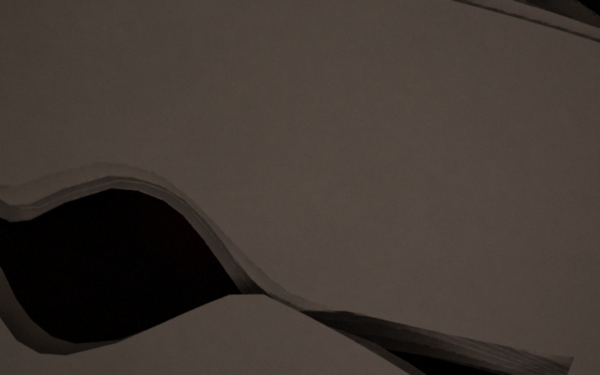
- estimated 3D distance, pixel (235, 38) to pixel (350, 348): 87 millimetres
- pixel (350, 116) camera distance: 601 millimetres
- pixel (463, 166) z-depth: 593 millimetres
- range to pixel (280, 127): 602 millimetres
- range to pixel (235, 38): 611 millimetres
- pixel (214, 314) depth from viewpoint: 588 millimetres
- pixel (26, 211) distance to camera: 618 millimetres
